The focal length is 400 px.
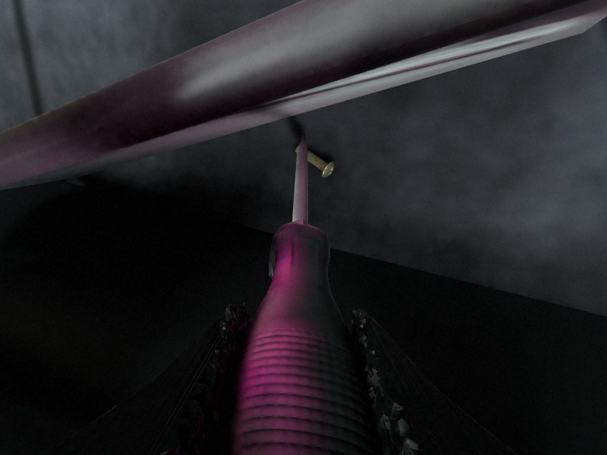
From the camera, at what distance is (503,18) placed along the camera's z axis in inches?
3.48

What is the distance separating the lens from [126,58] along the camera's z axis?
0.971ft

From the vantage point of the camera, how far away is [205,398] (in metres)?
0.06

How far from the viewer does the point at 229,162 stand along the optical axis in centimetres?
29.6

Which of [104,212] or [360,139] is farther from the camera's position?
[104,212]

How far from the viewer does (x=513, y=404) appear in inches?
7.08

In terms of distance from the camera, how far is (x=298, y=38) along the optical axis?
0.332 feet

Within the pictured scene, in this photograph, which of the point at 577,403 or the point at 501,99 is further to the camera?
the point at 501,99

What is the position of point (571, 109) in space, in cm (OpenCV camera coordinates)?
(13.3, -5.9, 20.7)

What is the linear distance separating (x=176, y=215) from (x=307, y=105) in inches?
6.06

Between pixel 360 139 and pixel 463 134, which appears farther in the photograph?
pixel 360 139

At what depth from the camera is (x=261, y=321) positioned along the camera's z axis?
85 mm

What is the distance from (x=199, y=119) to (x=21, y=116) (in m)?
0.33

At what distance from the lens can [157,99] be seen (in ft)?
0.41

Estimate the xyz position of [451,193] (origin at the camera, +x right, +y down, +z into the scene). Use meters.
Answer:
(0.088, -0.020, 0.245)

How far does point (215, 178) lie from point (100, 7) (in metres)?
0.15

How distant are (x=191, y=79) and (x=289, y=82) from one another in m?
0.03

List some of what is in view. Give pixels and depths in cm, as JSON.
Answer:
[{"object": "panel", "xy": [259, 77], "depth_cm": 11.0}, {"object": "screwdriver", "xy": [288, 377], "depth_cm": 6.9}]
